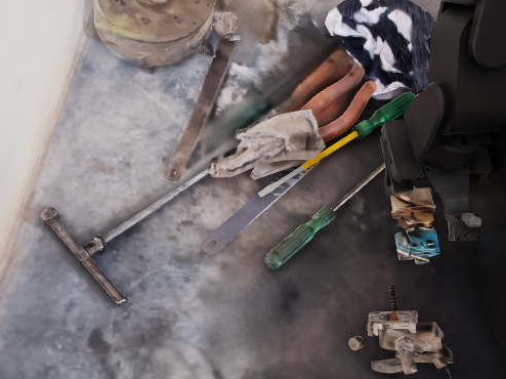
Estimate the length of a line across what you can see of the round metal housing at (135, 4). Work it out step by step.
Actual size ≈ 14.6 cm
Edge pixels: (93, 4), (213, 4)
Apparent size = 213 - 93 = 120 px
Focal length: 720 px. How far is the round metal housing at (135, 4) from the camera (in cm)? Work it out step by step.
Depth = focal length × actual size / apparent size = 720 × 14.6 / 120 = 87.6 cm
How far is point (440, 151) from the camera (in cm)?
67.8
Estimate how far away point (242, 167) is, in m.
0.84
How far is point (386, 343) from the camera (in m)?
0.75
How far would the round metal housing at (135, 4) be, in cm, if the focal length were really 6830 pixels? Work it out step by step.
Depth = focal length × actual size / apparent size = 6830 × 14.6 / 120 = 831.0 cm
